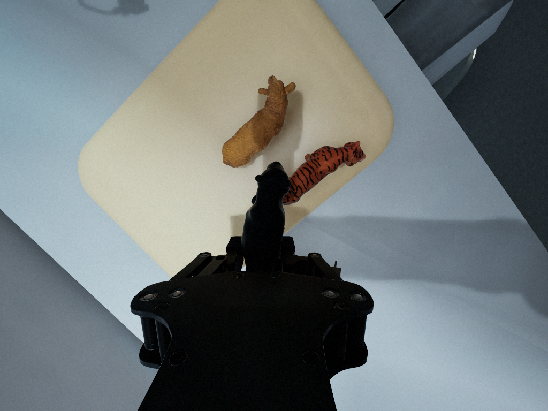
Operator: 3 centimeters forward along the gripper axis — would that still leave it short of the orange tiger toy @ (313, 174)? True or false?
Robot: True.
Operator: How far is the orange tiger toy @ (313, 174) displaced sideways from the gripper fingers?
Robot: My estimate is 4.3 centimeters right.
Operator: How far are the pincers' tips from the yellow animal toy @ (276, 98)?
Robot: The gap is 11.9 centimeters.
